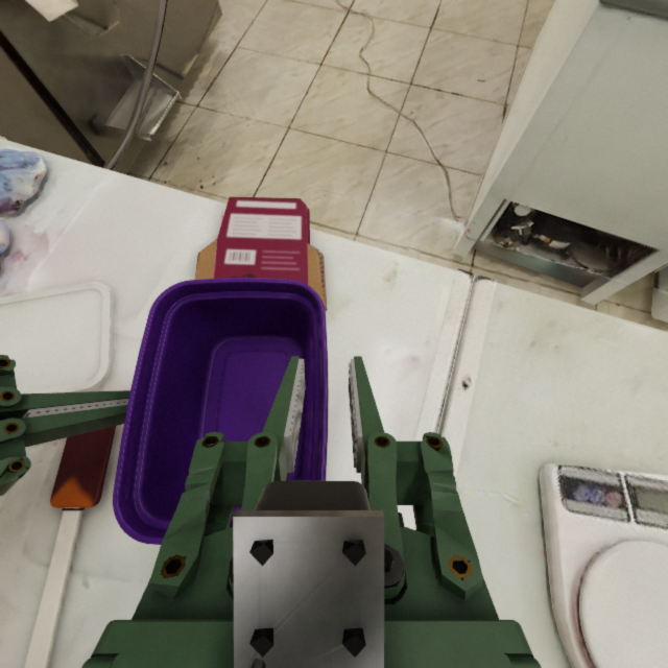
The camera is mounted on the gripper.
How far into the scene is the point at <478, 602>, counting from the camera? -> 8.3 cm
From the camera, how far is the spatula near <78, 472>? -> 32.1 cm
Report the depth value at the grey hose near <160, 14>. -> 121.9 cm
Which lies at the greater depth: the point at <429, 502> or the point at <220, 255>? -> The point at <220, 255>
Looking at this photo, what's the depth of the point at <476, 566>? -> 8.7 cm
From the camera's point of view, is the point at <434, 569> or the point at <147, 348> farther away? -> The point at <147, 348>
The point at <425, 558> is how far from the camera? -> 9.3 cm
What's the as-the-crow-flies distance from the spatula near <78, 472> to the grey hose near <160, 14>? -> 163.0 cm
